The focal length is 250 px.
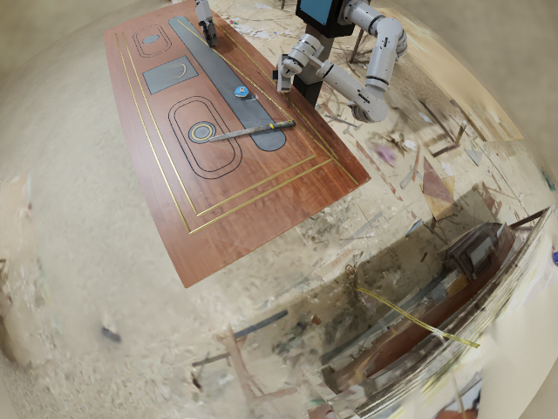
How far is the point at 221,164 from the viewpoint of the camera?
0.978 m

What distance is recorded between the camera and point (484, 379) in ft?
2.771

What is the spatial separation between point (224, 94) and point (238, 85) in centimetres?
9.7

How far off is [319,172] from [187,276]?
645 mm

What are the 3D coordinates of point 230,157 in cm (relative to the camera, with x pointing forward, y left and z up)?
(99.3, 19.6, 21.0)

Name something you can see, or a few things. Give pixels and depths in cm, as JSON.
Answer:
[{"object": "metal file", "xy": [285, 126], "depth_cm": 105.8}]

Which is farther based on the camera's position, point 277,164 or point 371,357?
point 371,357

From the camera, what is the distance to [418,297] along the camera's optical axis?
5.741 ft

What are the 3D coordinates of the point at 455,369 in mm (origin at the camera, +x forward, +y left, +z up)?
(871, -895, -811)

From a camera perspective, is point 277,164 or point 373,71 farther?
point 277,164

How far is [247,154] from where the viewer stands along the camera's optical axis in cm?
100.7

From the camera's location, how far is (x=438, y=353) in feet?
2.962

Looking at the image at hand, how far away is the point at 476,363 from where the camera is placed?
882 millimetres

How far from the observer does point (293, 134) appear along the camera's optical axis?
106.8 centimetres

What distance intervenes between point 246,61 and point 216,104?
37.6 centimetres

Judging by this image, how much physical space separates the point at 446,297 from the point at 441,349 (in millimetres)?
825

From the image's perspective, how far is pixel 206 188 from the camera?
3.065ft

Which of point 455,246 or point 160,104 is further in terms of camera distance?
point 455,246
